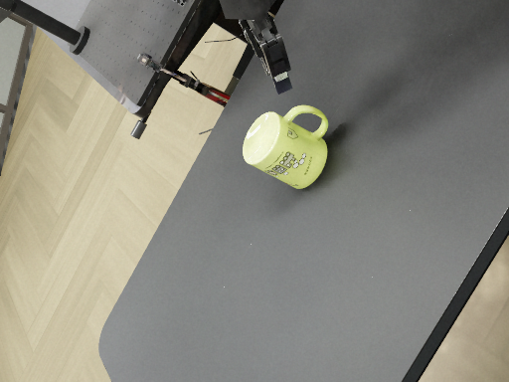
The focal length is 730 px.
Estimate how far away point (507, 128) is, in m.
0.84
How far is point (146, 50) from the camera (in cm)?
143.0
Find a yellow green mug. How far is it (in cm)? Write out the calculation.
Location: (298, 156)
Edges: (254, 122), (327, 158)
Apparent size = sqrt((327 - 254)**2 + (158 - 122)**2) = 81 px
Real size ~ 12.2 cm
Depth = focal length * real size / apparent size = 730 * 12.2 / 81 = 110.0 cm
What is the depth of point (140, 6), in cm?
154.9
